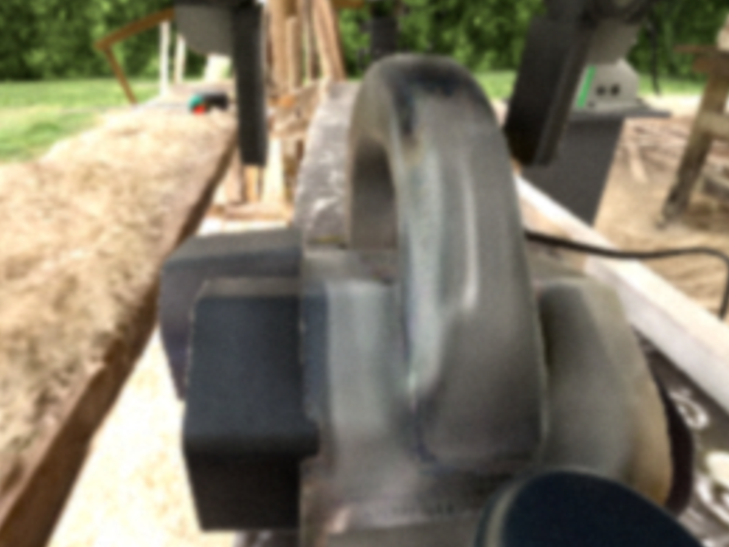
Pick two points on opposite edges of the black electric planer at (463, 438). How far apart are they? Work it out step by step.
True span ≈ 11.1 cm
Edges: (292, 532), (638, 344)
Span in pixels = sqrt((638 - 292)^2 + (532 - 344)^2) = 394 px
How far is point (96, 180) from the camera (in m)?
0.47
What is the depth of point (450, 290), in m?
0.10
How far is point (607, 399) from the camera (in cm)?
11.6
